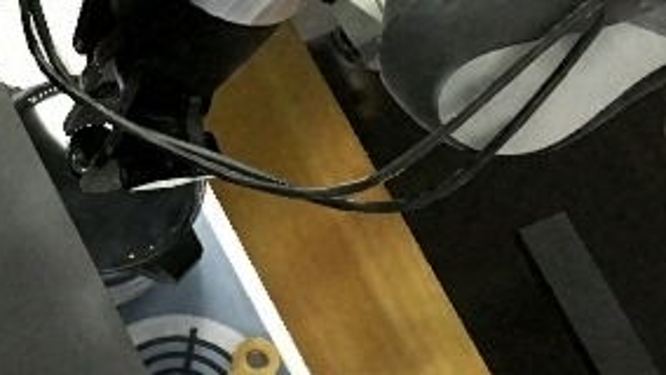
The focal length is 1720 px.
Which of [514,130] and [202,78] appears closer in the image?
[514,130]

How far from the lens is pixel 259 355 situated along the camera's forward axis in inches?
38.66

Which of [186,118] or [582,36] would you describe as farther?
[186,118]

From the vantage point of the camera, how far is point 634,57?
66.6 centimetres

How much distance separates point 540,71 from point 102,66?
287 mm

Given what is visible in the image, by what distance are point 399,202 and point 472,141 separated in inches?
1.72

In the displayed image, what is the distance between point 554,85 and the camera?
0.663 metres

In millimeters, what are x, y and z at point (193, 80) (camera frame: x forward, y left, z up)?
(813, 66, 50)

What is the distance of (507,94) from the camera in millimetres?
669

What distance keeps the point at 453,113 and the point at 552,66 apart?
45 millimetres

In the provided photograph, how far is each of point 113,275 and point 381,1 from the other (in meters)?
0.225

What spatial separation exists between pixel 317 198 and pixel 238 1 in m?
0.108

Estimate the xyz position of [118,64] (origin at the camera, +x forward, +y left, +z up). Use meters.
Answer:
(0.865, 0.107, 0.062)

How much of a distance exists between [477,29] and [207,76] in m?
0.192

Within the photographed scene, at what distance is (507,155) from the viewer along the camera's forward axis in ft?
2.315

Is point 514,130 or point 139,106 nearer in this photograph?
point 514,130

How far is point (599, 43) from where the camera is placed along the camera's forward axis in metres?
0.659

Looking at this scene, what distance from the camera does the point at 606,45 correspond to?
0.660 meters

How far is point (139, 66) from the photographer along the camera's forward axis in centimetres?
83.7

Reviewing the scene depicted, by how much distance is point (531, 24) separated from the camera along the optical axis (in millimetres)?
653

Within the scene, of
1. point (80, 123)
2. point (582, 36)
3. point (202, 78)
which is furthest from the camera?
point (80, 123)

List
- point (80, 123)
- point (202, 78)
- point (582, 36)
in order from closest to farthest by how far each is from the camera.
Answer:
point (582, 36) < point (202, 78) < point (80, 123)

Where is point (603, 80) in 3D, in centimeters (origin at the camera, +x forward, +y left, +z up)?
(67.2, -10.6, 4.2)
